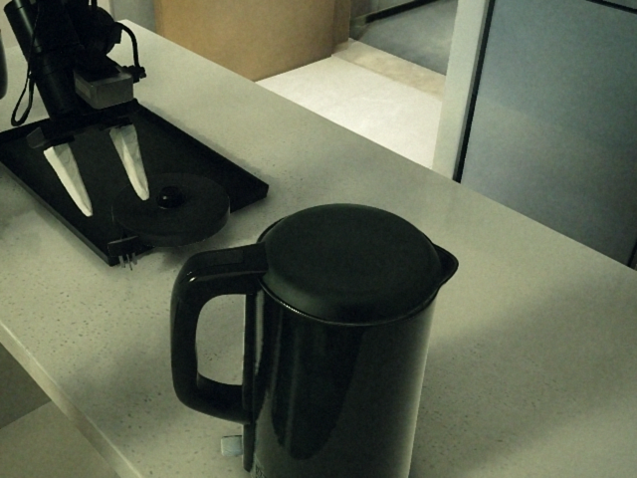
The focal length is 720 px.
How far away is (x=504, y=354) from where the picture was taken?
75.1cm

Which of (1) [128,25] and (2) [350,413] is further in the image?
(1) [128,25]

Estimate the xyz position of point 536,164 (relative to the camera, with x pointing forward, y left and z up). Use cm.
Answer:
(230.4, -69.7, 23.6)

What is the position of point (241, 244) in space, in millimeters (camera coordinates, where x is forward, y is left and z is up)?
(881, 94, -7)

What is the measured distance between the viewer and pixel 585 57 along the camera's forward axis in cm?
204.9

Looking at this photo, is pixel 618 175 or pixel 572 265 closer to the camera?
pixel 572 265

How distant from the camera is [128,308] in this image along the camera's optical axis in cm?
77.9

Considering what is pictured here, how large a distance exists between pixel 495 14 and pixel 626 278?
5.025ft

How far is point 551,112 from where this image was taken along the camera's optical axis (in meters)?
2.193

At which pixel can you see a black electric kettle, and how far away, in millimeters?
(321, 332), 460 millimeters

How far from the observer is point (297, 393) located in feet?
1.642

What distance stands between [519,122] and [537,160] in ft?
0.441

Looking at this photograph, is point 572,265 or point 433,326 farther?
point 572,265

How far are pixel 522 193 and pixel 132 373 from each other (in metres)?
1.911

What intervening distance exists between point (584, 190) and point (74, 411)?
1888 mm

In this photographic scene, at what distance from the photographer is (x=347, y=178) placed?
1.019m

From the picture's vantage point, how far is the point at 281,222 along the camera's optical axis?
521mm

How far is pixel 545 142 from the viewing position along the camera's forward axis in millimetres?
2250
